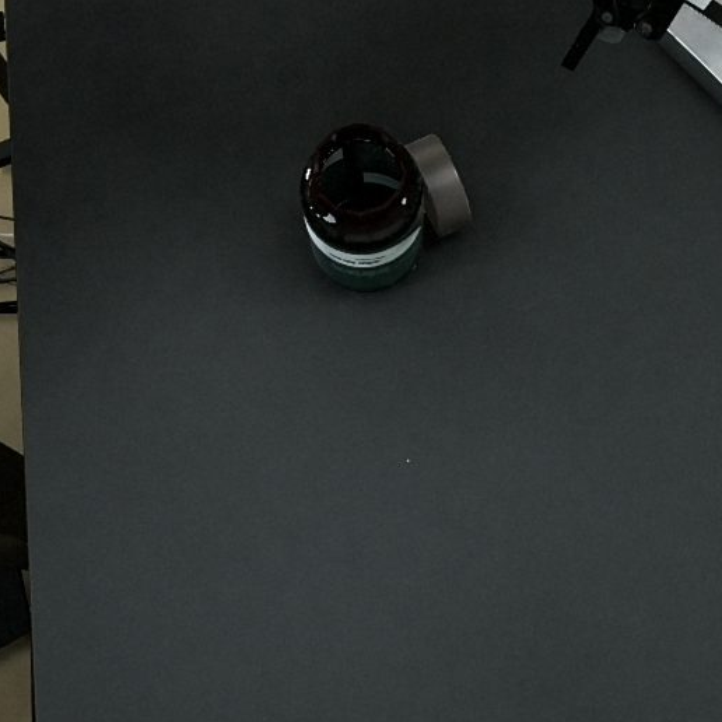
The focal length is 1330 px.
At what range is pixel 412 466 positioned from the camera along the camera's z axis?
74.0 cm

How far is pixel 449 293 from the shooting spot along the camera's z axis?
76.2cm

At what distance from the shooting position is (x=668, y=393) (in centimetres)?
74.3

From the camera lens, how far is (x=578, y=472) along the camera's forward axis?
0.735 m

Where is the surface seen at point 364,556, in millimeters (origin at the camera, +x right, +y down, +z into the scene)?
(2, 107, 730)

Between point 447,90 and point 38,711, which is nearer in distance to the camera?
point 38,711

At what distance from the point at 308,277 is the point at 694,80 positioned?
25.5cm

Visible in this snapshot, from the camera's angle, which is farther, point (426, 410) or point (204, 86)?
point (204, 86)

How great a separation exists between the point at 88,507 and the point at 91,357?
8.6 cm

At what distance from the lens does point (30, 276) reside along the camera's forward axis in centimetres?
77.5

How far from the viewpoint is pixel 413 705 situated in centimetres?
71.0

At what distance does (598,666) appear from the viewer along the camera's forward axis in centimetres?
71.0

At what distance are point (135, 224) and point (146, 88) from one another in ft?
0.278

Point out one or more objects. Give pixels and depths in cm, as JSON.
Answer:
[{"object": "bottle", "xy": [365, 246], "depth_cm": 67.9}]

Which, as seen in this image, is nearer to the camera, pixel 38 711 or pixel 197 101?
pixel 38 711

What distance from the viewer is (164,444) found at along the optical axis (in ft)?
2.457

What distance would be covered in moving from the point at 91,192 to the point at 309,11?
17.0 centimetres

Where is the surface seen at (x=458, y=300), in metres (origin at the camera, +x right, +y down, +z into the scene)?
(0.055, -0.035, 0.760)
